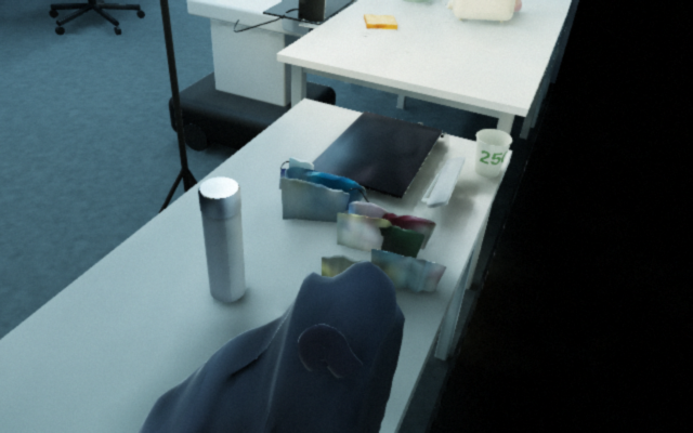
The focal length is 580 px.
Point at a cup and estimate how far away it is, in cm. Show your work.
Location: (487, 157)
Opposite edges: (491, 177), (494, 129)
Apparent size = √((494 − 491)² + (177 − 129)²) = 48 px
Actual size ≈ 11.4 cm
Depth = focal length × actual size / apparent size = 580 × 11.4 / 48 = 137.8 cm
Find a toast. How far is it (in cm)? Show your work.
Location: (371, 22)
Opposite edges: (364, 21), (396, 22)
Apparent size = √((396 − 364)² + (22 − 21)²) = 32 px
Actual size ≈ 11.5 cm
Depth = focal length × actual size / apparent size = 580 × 11.5 / 32 = 208.4 cm
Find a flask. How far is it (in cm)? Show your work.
Location: (219, 250)
Opposite edges: (204, 241), (242, 237)
Apparent size = √((242 − 204)² + (241 − 237)²) = 38 px
Actual size ≈ 5.9 cm
Depth = focal length × actual size / apparent size = 580 × 5.9 / 38 = 90.1 cm
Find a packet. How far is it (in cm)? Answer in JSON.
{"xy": [431, 275], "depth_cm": 104.0}
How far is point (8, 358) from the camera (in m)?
0.880
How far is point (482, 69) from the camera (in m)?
1.859
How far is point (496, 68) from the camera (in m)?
1.874
